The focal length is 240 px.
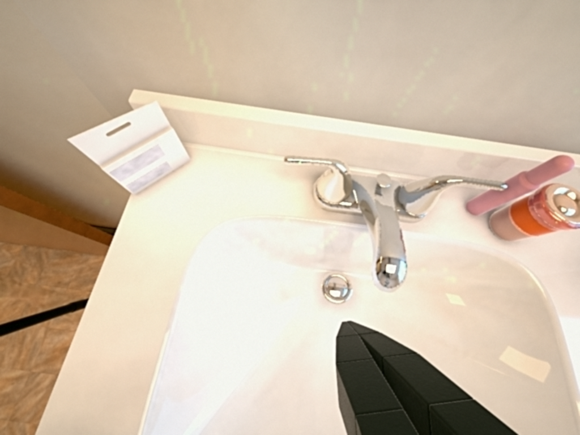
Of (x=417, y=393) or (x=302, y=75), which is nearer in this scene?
(x=417, y=393)

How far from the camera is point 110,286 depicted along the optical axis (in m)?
0.255

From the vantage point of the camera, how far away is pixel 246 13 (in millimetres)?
198

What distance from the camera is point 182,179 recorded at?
304 mm

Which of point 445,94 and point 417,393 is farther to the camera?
point 445,94

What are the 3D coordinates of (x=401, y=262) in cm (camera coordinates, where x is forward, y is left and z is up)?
(21.7, -10.0, -4.1)

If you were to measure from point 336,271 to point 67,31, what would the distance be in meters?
0.441

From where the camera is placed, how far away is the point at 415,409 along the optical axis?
0.261 feet

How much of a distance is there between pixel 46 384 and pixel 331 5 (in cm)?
142.1

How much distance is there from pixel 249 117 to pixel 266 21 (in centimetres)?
8.9

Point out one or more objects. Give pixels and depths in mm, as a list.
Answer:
- white packet [154,154]: 267 mm
- orange pink container [519,217]: 267 mm
- sink drain stopper [340,284]: 402 mm
- faucet handle [424,199]: 267 mm
- pink tube [563,163]: 212 mm

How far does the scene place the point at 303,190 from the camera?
0.309 m

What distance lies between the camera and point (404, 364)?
0.307ft

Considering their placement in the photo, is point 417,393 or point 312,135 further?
point 312,135

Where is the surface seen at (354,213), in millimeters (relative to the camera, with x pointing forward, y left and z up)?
(297, -80, 5)

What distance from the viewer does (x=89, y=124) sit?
363mm

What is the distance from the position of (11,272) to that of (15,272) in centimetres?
1.7

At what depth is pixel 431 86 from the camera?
0.237 meters
